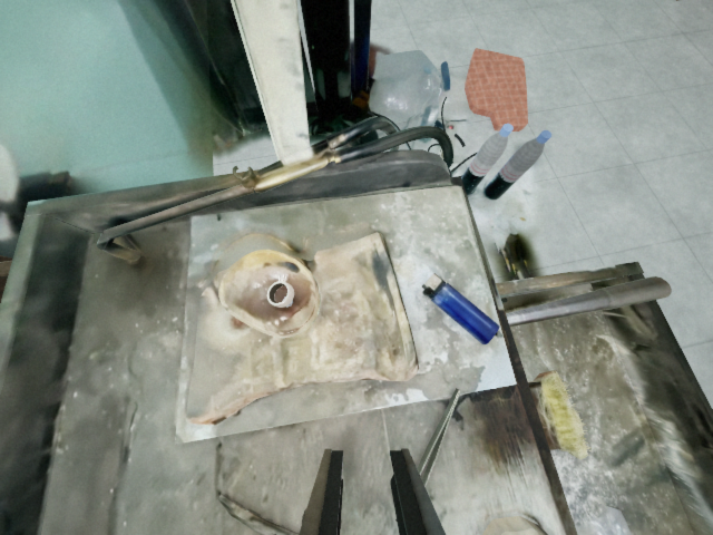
* **the scissors @ <264, 525> camera range:** 7.7 in
* **farther from lens, the metal tweezers @ <441, 431> or pixel <240, 226>:** Pixel <240, 226>
* **pixel <323, 290> to the scissors @ <264, 525> straight line:** 7.7 in
* **measured depth of the shallow round bowl @ <245, 276>:** 8.5 in
* **depth order the reddish-orange mat @ <487, 86> vs pixel <575, 298> - farther:** The reddish-orange mat @ <487, 86>
* **proximity winner pixel <563, 404> vs the gas torch @ <272, 181>:** The gas torch @ <272, 181>
* **pixel <652, 354> depth value:** 12.0 in
